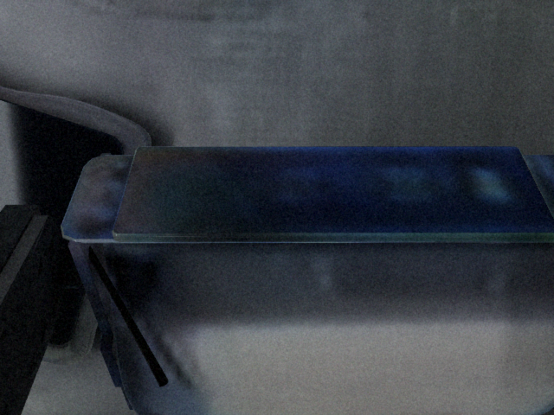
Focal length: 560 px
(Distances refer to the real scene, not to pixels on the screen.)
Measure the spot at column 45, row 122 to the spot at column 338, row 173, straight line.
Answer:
0.116 m.
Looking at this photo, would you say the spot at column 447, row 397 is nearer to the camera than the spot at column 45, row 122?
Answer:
Yes.
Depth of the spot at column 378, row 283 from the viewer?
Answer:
0.075 m.
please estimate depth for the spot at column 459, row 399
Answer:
0.086 m.
